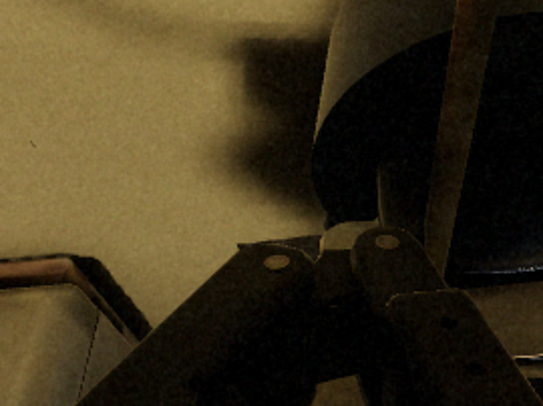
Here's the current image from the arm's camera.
How far does the camera sit from the spot at (415, 159) (mm)?
247
How far does the camera sit from the spot at (177, 238) (mm)?
309
Is the pointing axis of your fingers within 10 millimeters of the spot at (415, 159)?
no
sideways + vertical offset from gripper axis to the spot at (177, 238)
Measure in mm.
left by 99; down by 77
